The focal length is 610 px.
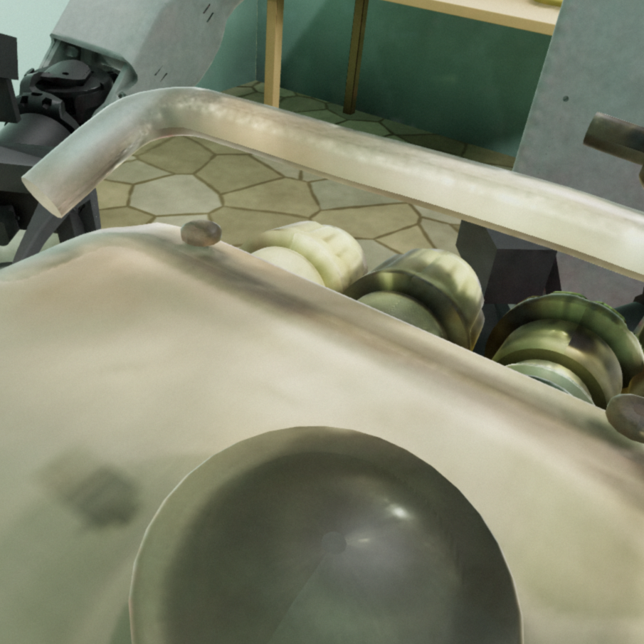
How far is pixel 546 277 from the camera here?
22.1 cm

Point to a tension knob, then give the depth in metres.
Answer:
(605, 333), 0.118 metres

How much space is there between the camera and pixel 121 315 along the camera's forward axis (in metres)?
0.087

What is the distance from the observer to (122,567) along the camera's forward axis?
0.058m

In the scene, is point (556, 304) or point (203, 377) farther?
point (556, 304)

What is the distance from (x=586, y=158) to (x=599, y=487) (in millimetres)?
442

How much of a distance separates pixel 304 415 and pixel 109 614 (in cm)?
3.0

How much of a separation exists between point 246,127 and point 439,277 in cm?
5.5

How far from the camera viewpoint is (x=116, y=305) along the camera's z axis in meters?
0.089

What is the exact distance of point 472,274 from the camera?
0.483 ft

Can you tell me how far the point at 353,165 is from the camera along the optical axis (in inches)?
3.37

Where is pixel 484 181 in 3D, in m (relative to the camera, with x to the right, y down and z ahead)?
(0.021, -0.018, 0.078)

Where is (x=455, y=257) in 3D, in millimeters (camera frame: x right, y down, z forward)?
(33, -16, 147)

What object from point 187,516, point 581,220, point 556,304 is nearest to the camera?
point 187,516

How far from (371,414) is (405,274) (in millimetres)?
55

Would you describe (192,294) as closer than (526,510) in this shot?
No

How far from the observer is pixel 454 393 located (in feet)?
0.269

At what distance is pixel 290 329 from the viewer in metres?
0.088
